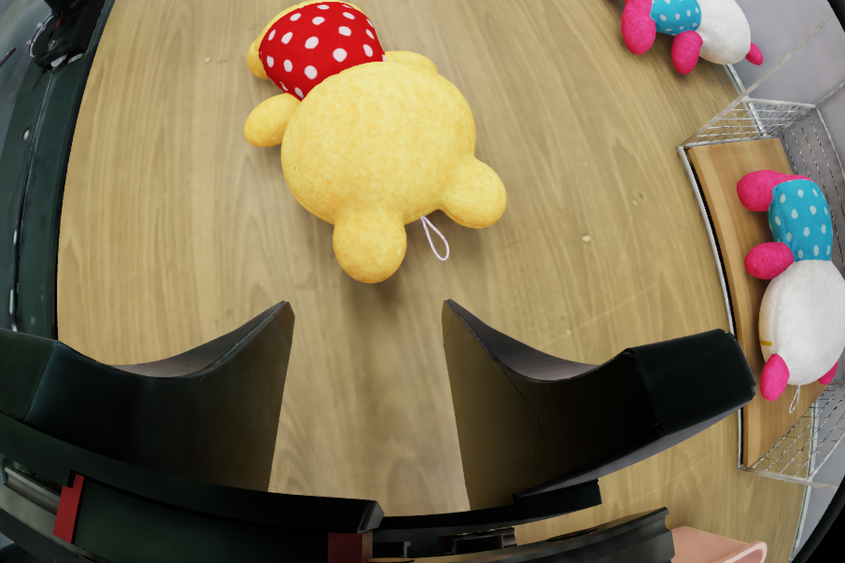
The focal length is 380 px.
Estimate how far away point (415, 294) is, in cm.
22.5
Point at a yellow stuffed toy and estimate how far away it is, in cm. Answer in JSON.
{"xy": [376, 175], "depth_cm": 16.8}
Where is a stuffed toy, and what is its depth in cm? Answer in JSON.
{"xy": [783, 199], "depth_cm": 17.0}
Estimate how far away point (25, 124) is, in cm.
27.7
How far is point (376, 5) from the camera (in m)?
0.292
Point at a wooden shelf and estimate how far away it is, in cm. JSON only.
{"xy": [710, 156], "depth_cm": 22.5}
